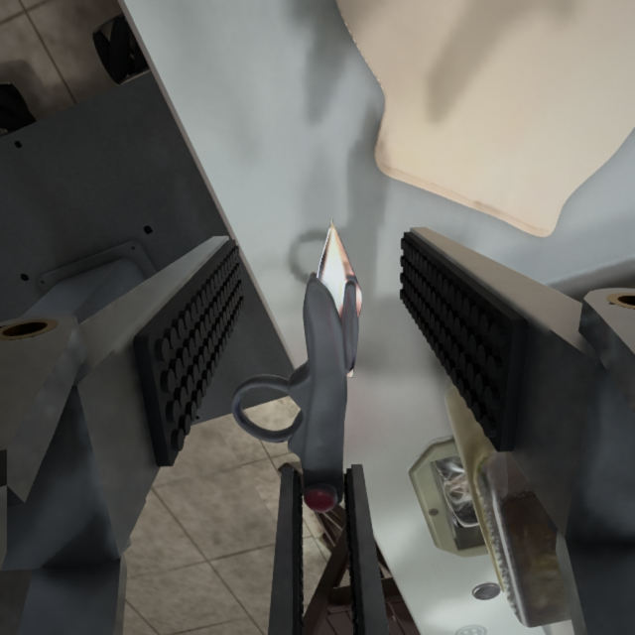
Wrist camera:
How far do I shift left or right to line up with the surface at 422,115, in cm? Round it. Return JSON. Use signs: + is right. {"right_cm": 5}
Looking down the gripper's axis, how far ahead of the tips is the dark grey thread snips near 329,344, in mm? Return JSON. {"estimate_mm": 22}
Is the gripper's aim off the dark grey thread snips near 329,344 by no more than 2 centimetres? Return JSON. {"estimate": false}
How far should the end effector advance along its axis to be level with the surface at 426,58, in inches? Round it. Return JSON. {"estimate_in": 4}
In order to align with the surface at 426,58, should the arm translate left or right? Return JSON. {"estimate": "right"}
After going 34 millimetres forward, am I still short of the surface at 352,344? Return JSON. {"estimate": false}
